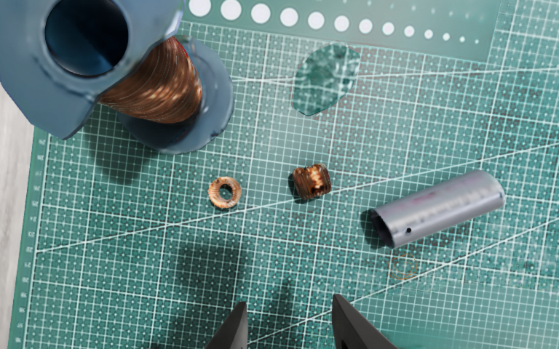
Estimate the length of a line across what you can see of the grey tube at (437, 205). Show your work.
Real size ~ 2.5 cm
Edges: (430, 186), (446, 228)
Size in the image = sqrt((446 - 430)**2 + (228 - 186)**2) = 45 px
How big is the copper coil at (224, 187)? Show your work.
Real size ~ 1.8 cm
Edges: (224, 176), (224, 207)
Size in the image = 207 - 176 = 31 px
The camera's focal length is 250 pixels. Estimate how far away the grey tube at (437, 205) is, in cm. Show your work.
Distance = focal length * real size / size in the image = 250 * 2.5 / 45 = 13.9 cm
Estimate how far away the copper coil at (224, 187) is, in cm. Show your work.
Distance = focal length * real size / size in the image = 250 * 1.8 / 31 = 14.5 cm
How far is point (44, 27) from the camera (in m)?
0.09
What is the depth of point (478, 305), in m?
0.17
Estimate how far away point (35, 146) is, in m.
0.16
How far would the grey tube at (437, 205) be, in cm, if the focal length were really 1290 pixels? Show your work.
Distance = focal length * real size / size in the image = 1290 * 2.5 / 45 = 71.7 cm
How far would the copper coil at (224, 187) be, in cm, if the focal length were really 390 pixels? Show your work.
Distance = focal length * real size / size in the image = 390 * 1.8 / 31 = 22.6 cm
